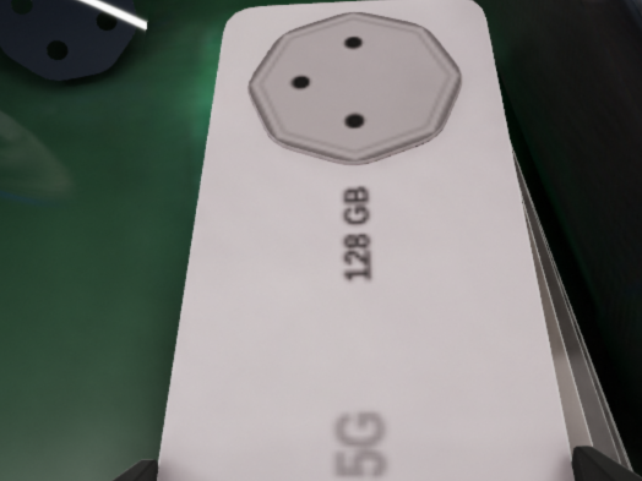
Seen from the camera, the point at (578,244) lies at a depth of 6.8 inches.
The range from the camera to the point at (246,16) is 7.1 inches.
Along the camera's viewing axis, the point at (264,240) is 5.4 inches out.
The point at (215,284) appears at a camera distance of 5.2 inches.
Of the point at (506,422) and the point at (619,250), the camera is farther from the point at (619,250).
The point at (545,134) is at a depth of 7.3 inches.
